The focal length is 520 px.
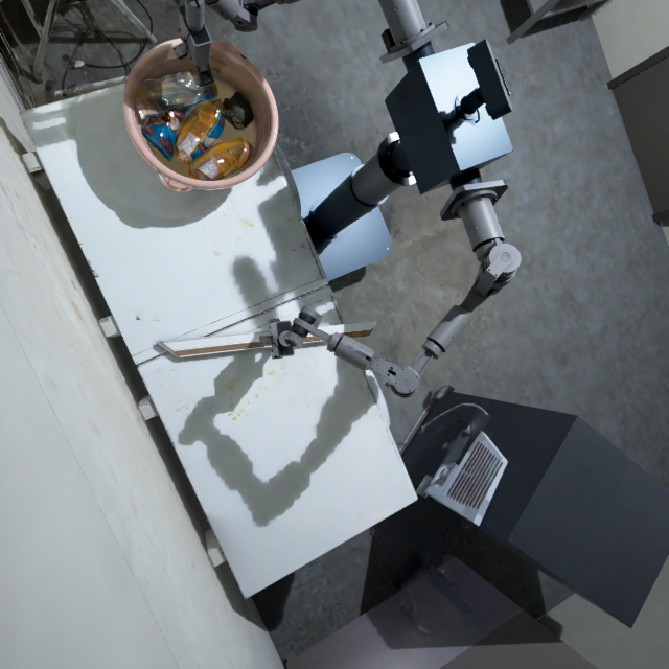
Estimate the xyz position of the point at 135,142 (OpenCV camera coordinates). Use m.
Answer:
(-0.520, -0.501, 1.349)

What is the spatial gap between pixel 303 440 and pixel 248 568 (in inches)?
16.52

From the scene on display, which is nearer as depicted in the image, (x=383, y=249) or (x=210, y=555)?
(x=210, y=555)

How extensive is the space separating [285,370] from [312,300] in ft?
0.782

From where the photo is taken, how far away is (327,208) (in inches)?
83.92

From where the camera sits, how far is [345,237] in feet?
7.974

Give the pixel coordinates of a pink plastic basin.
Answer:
[228, 55]

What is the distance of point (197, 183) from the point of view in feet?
4.564

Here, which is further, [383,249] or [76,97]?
[383,249]

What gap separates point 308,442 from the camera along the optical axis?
5.404ft

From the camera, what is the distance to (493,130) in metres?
1.253

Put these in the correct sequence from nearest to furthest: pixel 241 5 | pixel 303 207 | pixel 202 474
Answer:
pixel 241 5 < pixel 202 474 < pixel 303 207

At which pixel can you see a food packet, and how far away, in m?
[240, 151], 1.509 m

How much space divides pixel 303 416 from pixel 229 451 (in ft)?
0.823

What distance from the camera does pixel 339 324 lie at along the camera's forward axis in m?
1.680

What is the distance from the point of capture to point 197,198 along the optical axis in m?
1.555

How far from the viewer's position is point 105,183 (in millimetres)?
1482

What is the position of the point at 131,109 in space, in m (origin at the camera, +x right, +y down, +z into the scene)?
(-0.532, -0.589, 1.351)

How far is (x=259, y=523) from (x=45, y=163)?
3.990 ft
